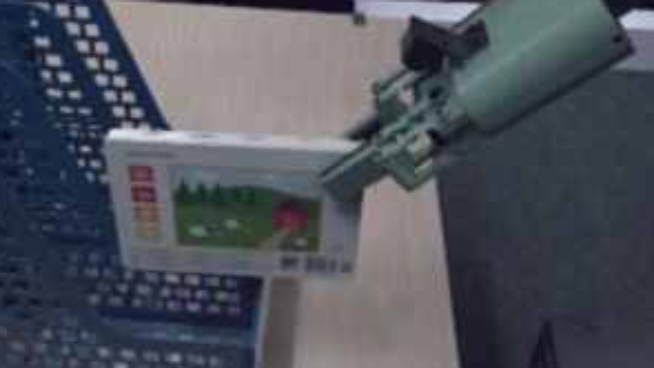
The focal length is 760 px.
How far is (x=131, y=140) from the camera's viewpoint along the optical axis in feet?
1.670

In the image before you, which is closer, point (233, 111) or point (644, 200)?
point (233, 111)

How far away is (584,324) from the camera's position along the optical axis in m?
1.084

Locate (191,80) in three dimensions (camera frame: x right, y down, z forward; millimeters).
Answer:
(-182, -138, 1018)

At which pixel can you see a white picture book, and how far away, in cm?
[213,225], 55.7 cm

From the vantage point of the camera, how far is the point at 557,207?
72.89 inches

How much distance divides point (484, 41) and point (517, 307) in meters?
1.239

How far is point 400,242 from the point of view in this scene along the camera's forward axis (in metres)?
0.810

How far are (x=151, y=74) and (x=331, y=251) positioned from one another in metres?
0.550

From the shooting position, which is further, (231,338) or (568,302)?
(568,302)

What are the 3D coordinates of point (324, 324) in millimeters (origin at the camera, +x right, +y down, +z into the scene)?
(-2, 132, 720)

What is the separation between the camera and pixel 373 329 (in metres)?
0.720

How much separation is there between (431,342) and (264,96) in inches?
16.86

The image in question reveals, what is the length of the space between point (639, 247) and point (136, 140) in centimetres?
152.1

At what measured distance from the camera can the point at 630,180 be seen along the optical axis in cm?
194.8

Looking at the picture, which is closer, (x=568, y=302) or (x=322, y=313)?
(x=322, y=313)

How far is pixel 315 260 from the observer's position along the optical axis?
1.897 feet

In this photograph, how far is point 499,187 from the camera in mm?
1894
